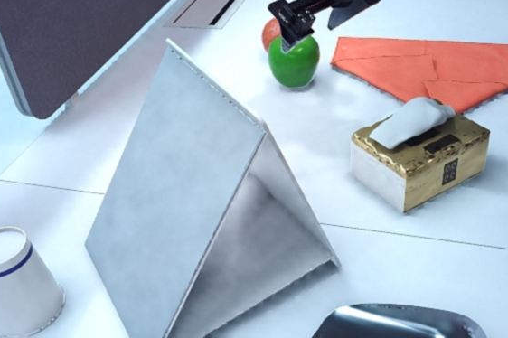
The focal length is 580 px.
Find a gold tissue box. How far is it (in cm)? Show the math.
Pixel: (418, 148)
Opposite edges: (364, 183), (472, 121)
Size in pixels = √((472 − 364)² + (183 − 121)²) = 125 px
True size ≈ 14.7 cm
Depth = focal length × true size ÷ size in pixels = 580 × 14.7 ÷ 125 = 68.2 cm
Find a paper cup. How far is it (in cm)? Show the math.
Pixel: (7, 258)
Opposite edges: (0, 227), (35, 334)
Size in pixels = √((35 − 0)² + (334 − 227)²) = 113 px
True size ≈ 11.0 cm
Depth = focal length × true size ÷ size in pixels = 580 × 11.0 ÷ 113 = 56.5 cm
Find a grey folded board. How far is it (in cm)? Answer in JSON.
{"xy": [159, 253], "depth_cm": 54.1}
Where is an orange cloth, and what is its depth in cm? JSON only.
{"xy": [396, 59], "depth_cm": 93.2}
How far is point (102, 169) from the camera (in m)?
0.784
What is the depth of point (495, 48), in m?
0.962
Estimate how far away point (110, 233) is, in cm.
62.0
